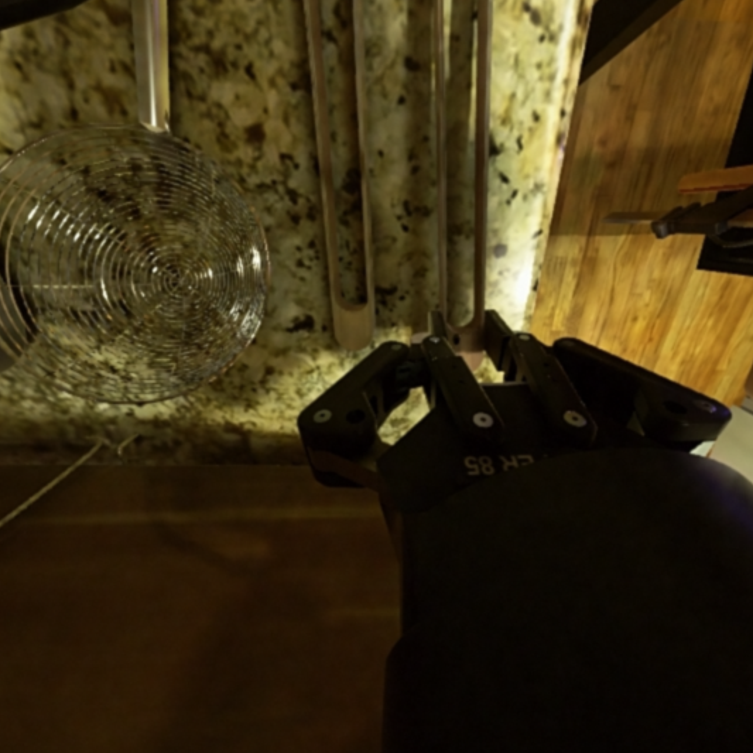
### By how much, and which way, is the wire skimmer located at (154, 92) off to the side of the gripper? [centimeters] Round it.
15 centimeters left

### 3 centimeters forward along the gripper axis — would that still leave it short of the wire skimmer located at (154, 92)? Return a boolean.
false

